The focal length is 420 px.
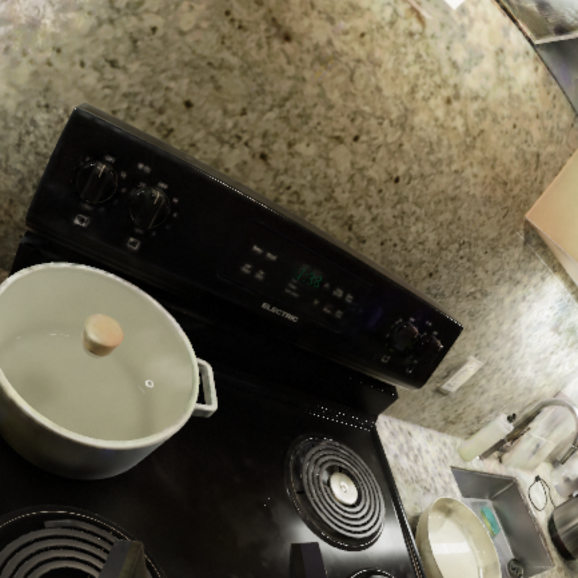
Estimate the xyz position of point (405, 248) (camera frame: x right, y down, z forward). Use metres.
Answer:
(0.212, -0.072, 0.745)

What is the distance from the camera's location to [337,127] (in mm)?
587

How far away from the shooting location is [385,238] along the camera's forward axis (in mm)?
723

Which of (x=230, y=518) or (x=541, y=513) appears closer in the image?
(x=230, y=518)

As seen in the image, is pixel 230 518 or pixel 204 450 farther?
pixel 204 450

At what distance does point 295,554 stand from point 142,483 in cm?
42.7

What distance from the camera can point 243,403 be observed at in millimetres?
671

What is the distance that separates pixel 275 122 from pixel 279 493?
0.537 metres

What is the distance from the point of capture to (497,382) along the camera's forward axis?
109.3 cm

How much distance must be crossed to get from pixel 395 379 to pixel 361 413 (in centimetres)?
12.0

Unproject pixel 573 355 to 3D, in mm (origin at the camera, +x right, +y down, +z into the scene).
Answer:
(910, 208, 1122)

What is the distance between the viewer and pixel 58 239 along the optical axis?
481mm

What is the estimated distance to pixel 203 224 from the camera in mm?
526

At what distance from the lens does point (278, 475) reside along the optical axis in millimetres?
596

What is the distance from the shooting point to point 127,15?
433mm

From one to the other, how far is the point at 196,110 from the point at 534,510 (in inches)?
64.03

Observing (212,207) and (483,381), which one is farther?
(483,381)
